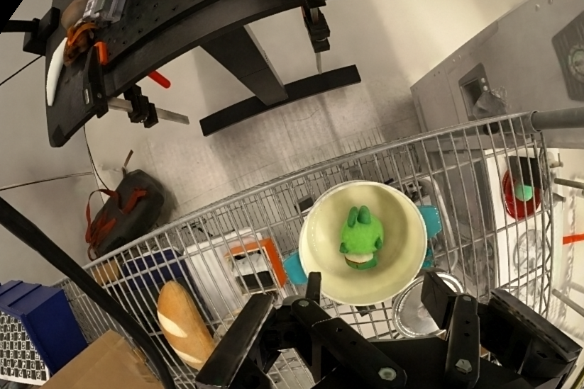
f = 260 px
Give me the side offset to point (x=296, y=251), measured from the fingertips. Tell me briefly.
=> 6.0 centimeters to the left, more or less.
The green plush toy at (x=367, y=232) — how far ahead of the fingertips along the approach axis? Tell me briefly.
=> Around 9.7 centimeters forward.
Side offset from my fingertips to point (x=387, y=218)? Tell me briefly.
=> For point (x=387, y=218): 4.0 centimeters to the right.
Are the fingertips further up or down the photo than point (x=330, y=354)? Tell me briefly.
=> In the photo, the fingertips appear further up.
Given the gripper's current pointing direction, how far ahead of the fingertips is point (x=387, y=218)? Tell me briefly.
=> 13.2 centimeters more.
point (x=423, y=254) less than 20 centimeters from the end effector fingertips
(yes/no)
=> yes
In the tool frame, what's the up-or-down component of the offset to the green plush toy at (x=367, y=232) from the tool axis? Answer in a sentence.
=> You need 0.7 centimeters up.
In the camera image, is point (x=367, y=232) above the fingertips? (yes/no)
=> Yes.
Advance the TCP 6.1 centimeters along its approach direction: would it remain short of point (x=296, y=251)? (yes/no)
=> yes
